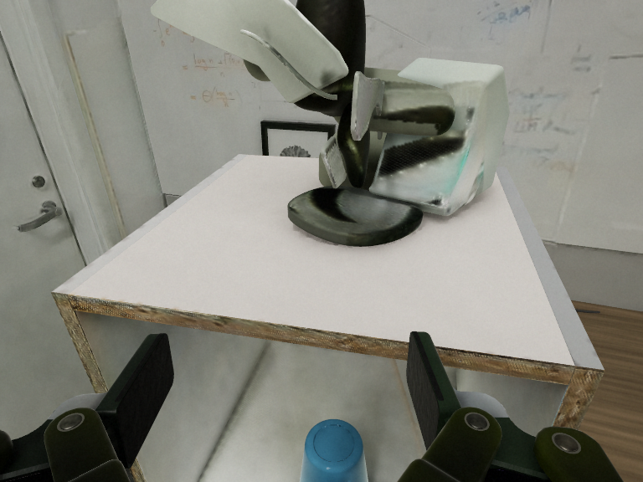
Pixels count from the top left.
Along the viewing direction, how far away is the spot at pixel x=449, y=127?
roughly 28.2 cm
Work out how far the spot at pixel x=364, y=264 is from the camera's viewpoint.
roughly 27.0 cm
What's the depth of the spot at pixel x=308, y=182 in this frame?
roughly 40.7 cm
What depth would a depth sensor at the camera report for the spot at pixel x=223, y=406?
roughly 49.4 cm
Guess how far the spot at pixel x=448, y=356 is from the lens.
roughly 20.3 cm
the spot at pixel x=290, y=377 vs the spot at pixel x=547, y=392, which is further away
the spot at pixel x=290, y=377
